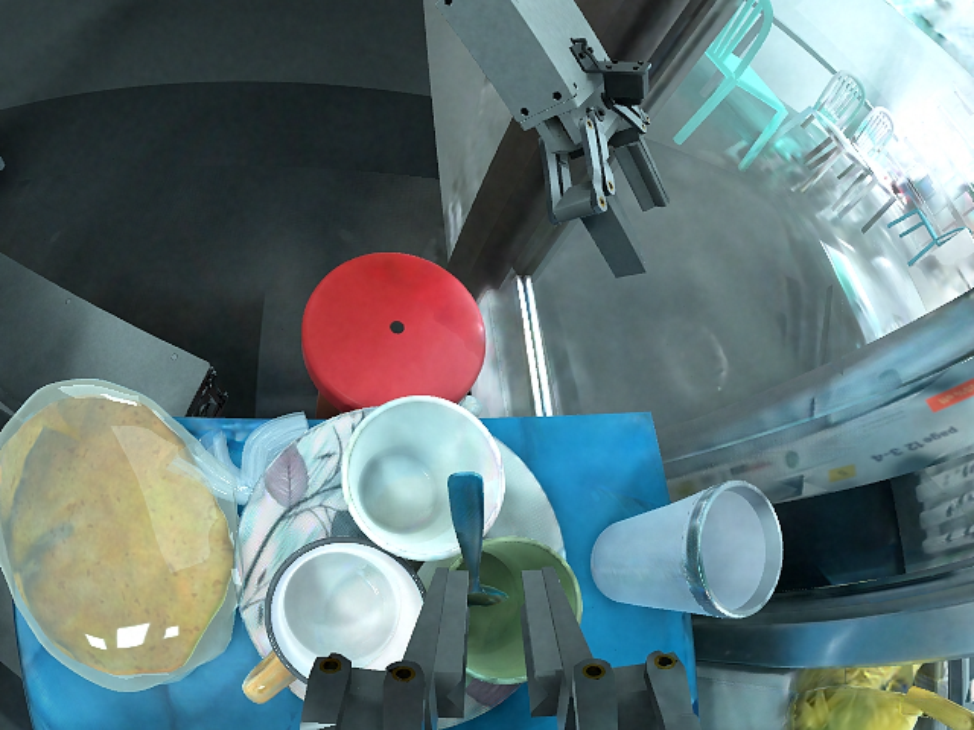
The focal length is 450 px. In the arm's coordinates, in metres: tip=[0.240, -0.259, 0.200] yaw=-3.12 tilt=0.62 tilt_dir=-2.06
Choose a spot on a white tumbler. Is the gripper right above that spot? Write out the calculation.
White tumbler: pixel (677, 543)
Spot straight below the gripper: (422, 579)
Error right in the image ≈ 0.130 m
Error up in the image ≈ 0.017 m
Image right, in the arm's axes = (cos(yaw), sin(yaw)) = (cos(-3.12), sin(-3.12)) = (-1.000, -0.022)
Image up, in the arm's axes = (-sin(yaw), cos(yaw)) = (0.022, -1.000)
Move = error right × image right + error up × image up = 0.130 × (-1.000, -0.022) + 0.017 × (0.022, -1.000) = (-0.130, -0.020) m
Target = tip + move = (0.240, -0.259) + (-0.130, -0.020) = (0.110, -0.279) m
Distance to move = √((-0.130)² + (-0.020)²) = 0.132 m
Lined up (within 0.02 m)? 0.132 ≥ 0.02, so no
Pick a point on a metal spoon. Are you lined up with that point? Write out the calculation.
Metal spoon: pixel (467, 525)
Spot straight below the gripper: (422, 579)
Error right in the image ≈ -0.007 m, ignoring height (the point only appears right of the landing spot because of the viewpoint)
Error up in the image ≈ 0.028 m
Image right, in the arm's axes = (cos(yaw), sin(yaw)) = (cos(-3.12), sin(-3.12)) = (-1.000, -0.022)
Image up, in the arm's axes = (-sin(yaw), cos(yaw)) = (0.022, -1.000)
Move = error right × image right + error up × image up = -0.007 × (-1.000, -0.022) + 0.028 × (0.022, -1.000) = (0.008, -0.028) m
Target = tip + move = (0.240, -0.259) + (0.008, -0.028) = (0.248, -0.287) m
Distance to move = √(0.008² + (-0.028)²) = 0.029 m
Lined up (within 0.02 m)? 0.029 ≥ 0.02, so no
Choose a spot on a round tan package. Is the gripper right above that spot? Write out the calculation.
Round tan package: pixel (124, 560)
Spot straight below the gripper: (422, 579)
Error right in the image ≈ -0.198 m
Error up in the image ≈ -0.013 m, ignoring height (the point only appears above the landing spot because of the viewpoint)
Image right, in the arm's axes = (cos(yaw), sin(yaw)) = (cos(-3.12), sin(-3.12)) = (-1.000, -0.022)
Image up, in the arm's axes = (-sin(yaw), cos(yaw)) = (0.022, -1.000)
Move = error right × image right + error up × image up = -0.198 × (-1.000, -0.022) + (-0.013) × (0.022, -1.000) = (0.198, 0.017) m
Target = tip + move = (0.240, -0.259) + (0.198, 0.017) = (0.438, -0.242) m
Distance to move = √(0.198² + 0.017²) = 0.199 m
Lined up (within 0.02 m)? 0.199 ≥ 0.02, so no
